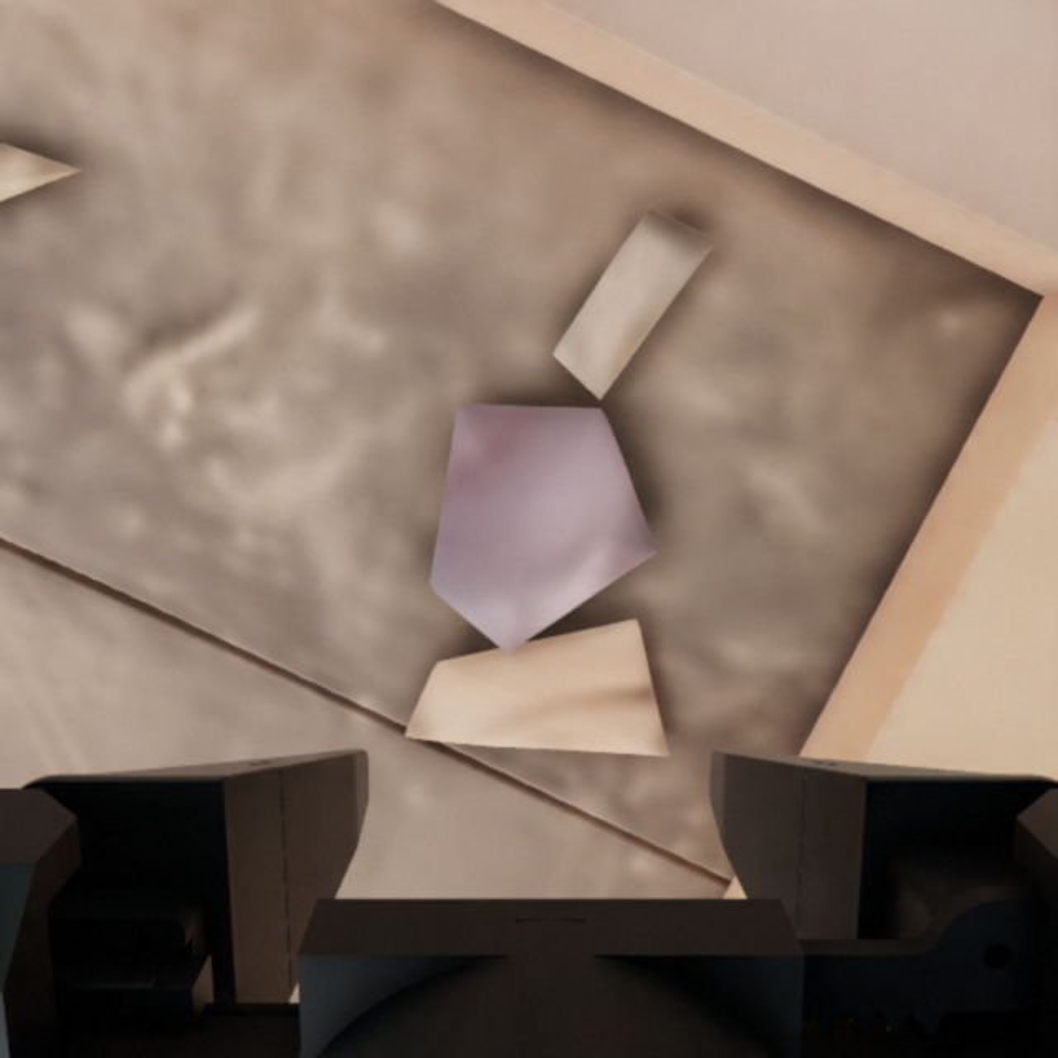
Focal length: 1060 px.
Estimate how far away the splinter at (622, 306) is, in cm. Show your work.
True size ≈ 3.7 cm
Opposite edges: (573, 374), (684, 223)
Size in pixels = √((684 − 573)² + (374 − 223)²) = 187 px
Depth = focal length × true size ÷ size in pixels = 1060 × 3.7 ÷ 187 = 21.0 cm
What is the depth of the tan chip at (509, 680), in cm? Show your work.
True size ≈ 4.9 cm
Opposite edges: (430, 676), (652, 688)
Size in pixels = √((652 − 430)² + (688 − 676)²) = 222 px
Depth = focal length × true size ÷ size in pixels = 1060 × 4.9 ÷ 222 = 23.4 cm
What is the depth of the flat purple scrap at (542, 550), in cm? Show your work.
True size ≈ 4.8 cm
Opposite edges: (540, 631), (548, 406)
Size in pixels = √((548 − 540)² + (631 − 406)²) = 225 px
Depth = focal length × true size ÷ size in pixels = 1060 × 4.8 ÷ 225 = 22.6 cm
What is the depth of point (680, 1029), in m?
0.093
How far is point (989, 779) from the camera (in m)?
0.135
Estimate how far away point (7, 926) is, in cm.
10.9
